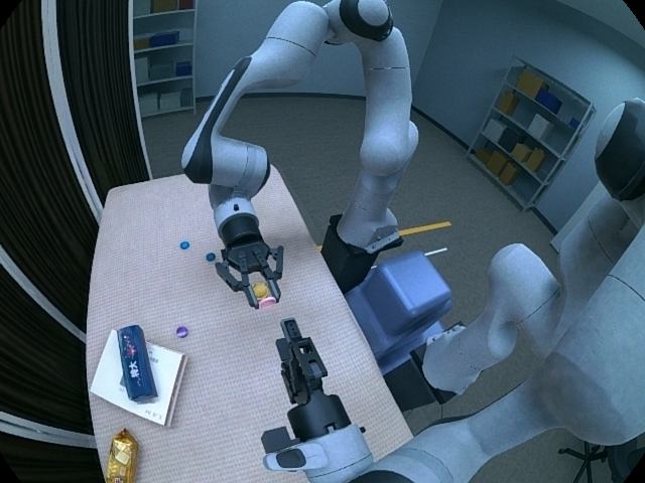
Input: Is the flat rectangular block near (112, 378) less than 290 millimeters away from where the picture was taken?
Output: no
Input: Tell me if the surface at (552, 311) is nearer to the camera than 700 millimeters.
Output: yes
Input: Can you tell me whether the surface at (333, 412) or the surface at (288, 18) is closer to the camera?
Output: the surface at (333, 412)
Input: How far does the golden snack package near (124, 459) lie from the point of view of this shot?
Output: 294 millimeters
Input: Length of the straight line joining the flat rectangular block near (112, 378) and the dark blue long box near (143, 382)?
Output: 103 millimeters
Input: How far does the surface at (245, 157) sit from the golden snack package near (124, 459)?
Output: 670 millimeters
